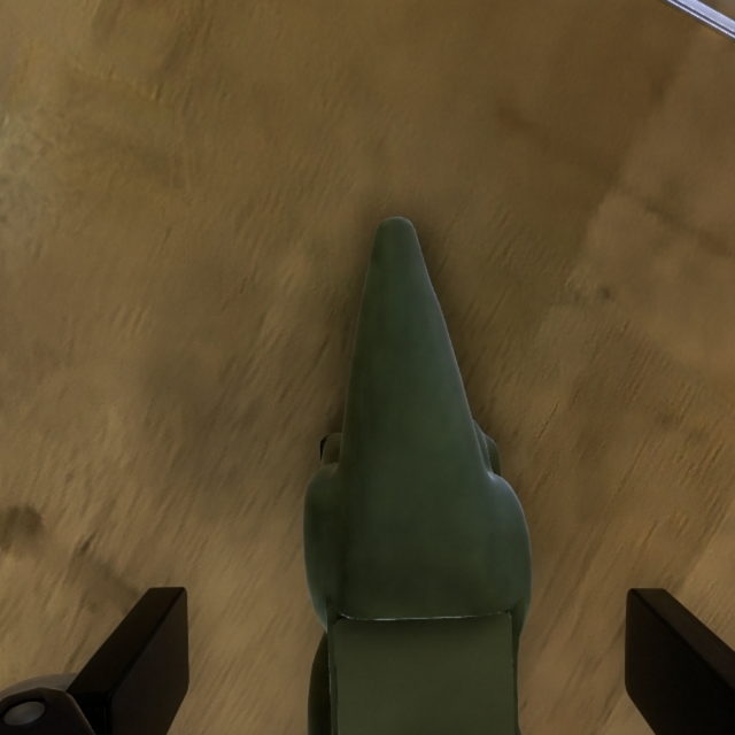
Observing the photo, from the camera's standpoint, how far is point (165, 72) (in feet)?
0.48

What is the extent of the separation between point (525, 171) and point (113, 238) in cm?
10.0

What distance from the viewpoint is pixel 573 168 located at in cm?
14.8

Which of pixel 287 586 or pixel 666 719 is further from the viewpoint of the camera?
pixel 287 586

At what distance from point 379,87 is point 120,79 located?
0.200 ft

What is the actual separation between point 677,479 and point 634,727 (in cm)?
6.5

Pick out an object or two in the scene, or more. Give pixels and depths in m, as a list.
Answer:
- green dinosaur toy (412, 572): 0.099 m

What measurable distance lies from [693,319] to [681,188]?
3.2 cm

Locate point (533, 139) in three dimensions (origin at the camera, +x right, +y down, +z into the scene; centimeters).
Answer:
(3.9, -5.4, 14.7)

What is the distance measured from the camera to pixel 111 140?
147 mm

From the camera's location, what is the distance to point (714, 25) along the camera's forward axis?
146 millimetres

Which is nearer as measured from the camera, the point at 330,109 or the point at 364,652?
the point at 364,652

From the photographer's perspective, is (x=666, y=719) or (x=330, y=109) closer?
(x=666, y=719)

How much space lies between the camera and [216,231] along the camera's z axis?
149 mm

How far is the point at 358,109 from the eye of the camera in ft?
0.48

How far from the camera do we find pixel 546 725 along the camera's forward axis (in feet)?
0.52

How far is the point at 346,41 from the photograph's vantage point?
145 millimetres

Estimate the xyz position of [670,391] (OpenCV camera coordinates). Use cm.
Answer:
(7.4, 0.6, 15.2)
